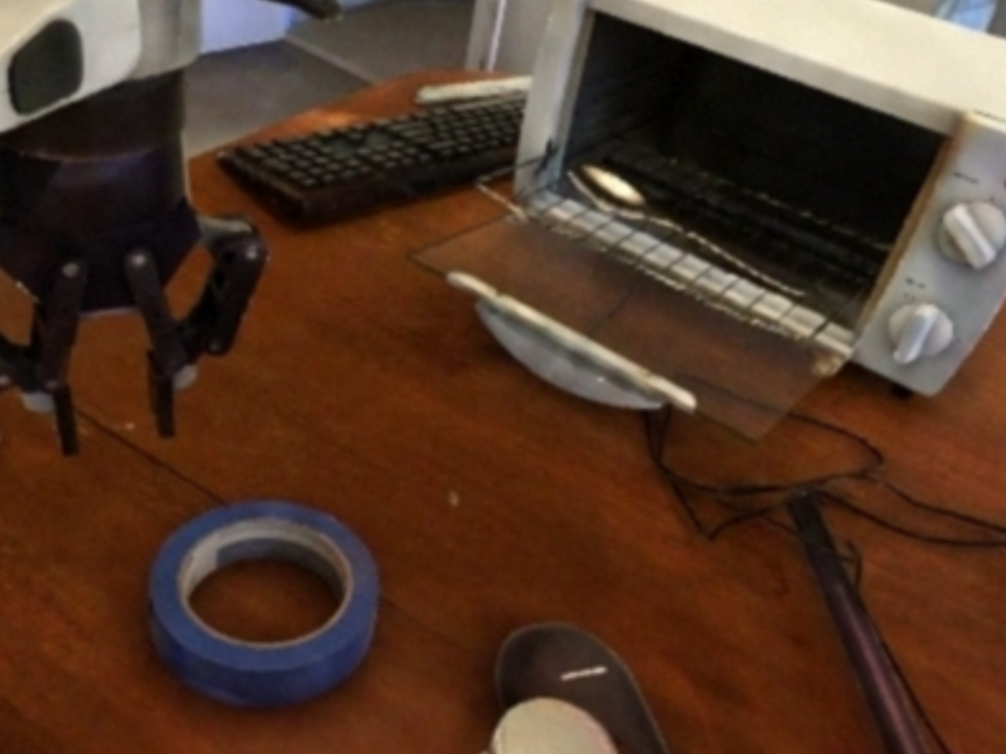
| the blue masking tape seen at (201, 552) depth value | 19.6 inches |
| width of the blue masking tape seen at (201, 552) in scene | 4.1 inches |
